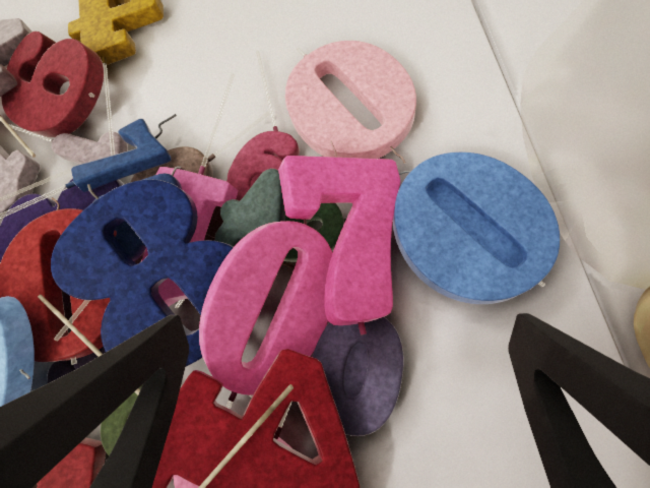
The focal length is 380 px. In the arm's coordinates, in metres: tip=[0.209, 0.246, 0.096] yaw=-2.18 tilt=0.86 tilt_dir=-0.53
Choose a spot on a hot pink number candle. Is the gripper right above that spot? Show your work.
Hot pink number candle: pixel (226, 345)
Spot straight below the gripper: (357, 343)
Offset right in the image ~ -0.050 m
Offset up in the image ~ -0.002 m
Image right, in the arm's axes = (cos(yaw), sin(yaw)) = (cos(-2.18), sin(-2.18)) = (-0.572, -0.820)
Image up, in the arm's axes = (-sin(yaw), cos(yaw)) = (0.820, -0.572)
Move = offset right * image right + offset up * image up = -0.050 * (-0.572, -0.820) + (-0.002) * (0.820, -0.572) = (0.027, 0.042) m
New position = tip + move = (0.209, 0.246) + (0.027, 0.042) = (0.236, 0.288) m
Length of the move = sqrt(0.027**2 + 0.042**2) = 0.050 m
Lined up (within 0.02 m)? 0.050 >= 0.02, so no
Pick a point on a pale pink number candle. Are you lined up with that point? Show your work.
Pale pink number candle: pixel (304, 104)
Spot straight below the gripper: (357, 343)
Offset right in the image ~ -0.025 m
Offset up in the image ~ 0.124 m
Image right, in the arm's axes = (cos(yaw), sin(yaw)) = (cos(-2.18), sin(-2.18)) = (-0.572, -0.820)
Image up, in the arm's axes = (-sin(yaw), cos(yaw)) = (0.820, -0.572)
Move = offset right * image right + offset up * image up = -0.025 * (-0.572, -0.820) + 0.124 * (0.820, -0.572) = (0.116, -0.050) m
New position = tip + move = (0.209, 0.246) + (0.116, -0.050) = (0.325, 0.196) m
Length of the move = sqrt(0.116**2 + (-0.050)**2) = 0.126 m
Lined up (within 0.02 m)? 0.126 >= 0.02, so no
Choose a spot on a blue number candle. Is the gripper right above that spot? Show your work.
Blue number candle: pixel (462, 223)
Spot straight below the gripper: (357, 343)
Offset right in the image ~ 0.049 m
Offset up in the image ~ 0.052 m
Image right, in the arm's axes = (cos(yaw), sin(yaw)) = (cos(-2.18), sin(-2.18)) = (-0.572, -0.820)
Image up, in the arm's axes = (-sin(yaw), cos(yaw)) = (0.820, -0.572)
Move = offset right * image right + offset up * image up = 0.049 * (-0.572, -0.820) + 0.052 * (0.820, -0.572) = (0.015, -0.070) m
New position = tip + move = (0.209, 0.246) + (0.015, -0.070) = (0.224, 0.176) m
Length of the move = sqrt(0.015**2 + (-0.070)**2) = 0.072 m
Lined up (within 0.02 m)? 0.072 >= 0.02, so no
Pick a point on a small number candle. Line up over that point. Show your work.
Small number candle: pixel (70, 149)
Spot straight below the gripper: (357, 343)
Offset right in the image ~ -0.162 m
Offset up in the image ~ 0.109 m
Image right, in the arm's axes = (cos(yaw), sin(yaw)) = (cos(-2.18), sin(-2.18)) = (-0.572, -0.820)
Image up, in the arm's axes = (-sin(yaw), cos(yaw)) = (0.820, -0.572)
Move = offset right * image right + offset up * image up = -0.162 * (-0.572, -0.820) + 0.109 * (0.820, -0.572) = (0.182, 0.070) m
New position = tip + move = (0.209, 0.246) + (0.182, 0.070) = (0.391, 0.316) m
Length of the move = sqrt(0.182**2 + 0.070**2) = 0.195 m
Lined up before moving (within 0.02 m)? 0.195 >= 0.02, so no
